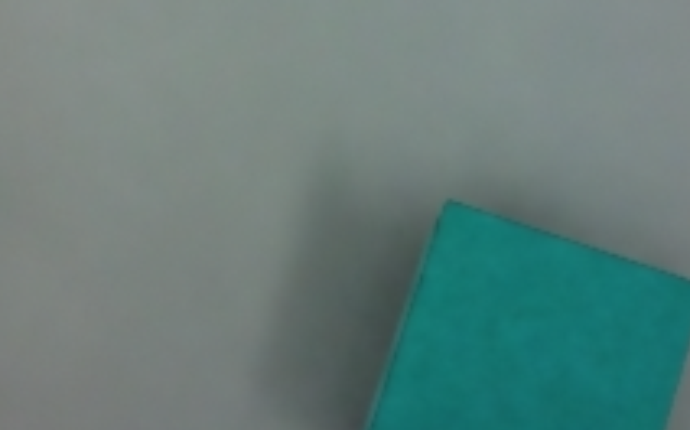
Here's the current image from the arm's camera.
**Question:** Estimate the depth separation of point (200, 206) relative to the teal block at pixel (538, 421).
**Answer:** roughly 0.045 metres

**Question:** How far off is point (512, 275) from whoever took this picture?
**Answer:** roughly 0.231 metres

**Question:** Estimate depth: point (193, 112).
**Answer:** roughly 0.275 metres

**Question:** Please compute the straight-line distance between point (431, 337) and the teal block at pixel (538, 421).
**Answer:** roughly 0.019 metres

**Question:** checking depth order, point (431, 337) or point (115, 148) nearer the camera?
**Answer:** point (431, 337)

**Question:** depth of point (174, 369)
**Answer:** roughly 0.266 metres

